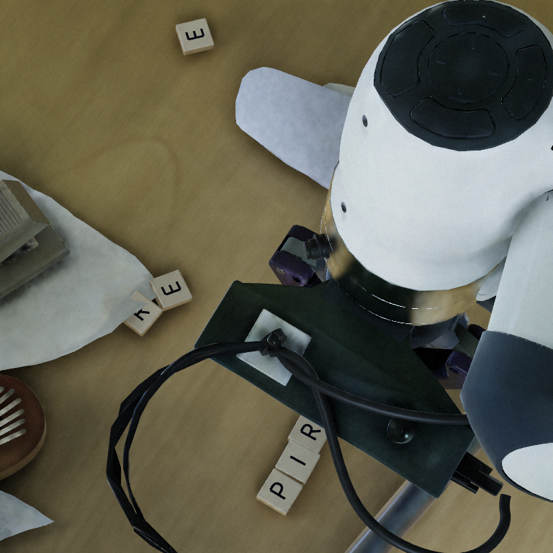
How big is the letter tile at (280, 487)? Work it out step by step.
Actual size ≈ 1.9 cm
Opposite edges: (270, 506), (288, 476)
Size in pixels = √((288 − 270)² + (506 − 476)²) = 35 px
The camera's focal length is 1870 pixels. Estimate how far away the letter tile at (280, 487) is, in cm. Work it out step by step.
Distance from the camera = focal length × actual size ÷ size in pixels = 1870 × 1.9 ÷ 35 = 101.5 cm
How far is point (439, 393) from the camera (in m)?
0.86
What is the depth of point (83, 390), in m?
1.05
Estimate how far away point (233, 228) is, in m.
1.09
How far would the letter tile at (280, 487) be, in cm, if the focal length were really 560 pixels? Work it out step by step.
Distance from the camera = focal length × actual size ÷ size in pixels = 560 × 1.9 ÷ 35 = 30.4 cm
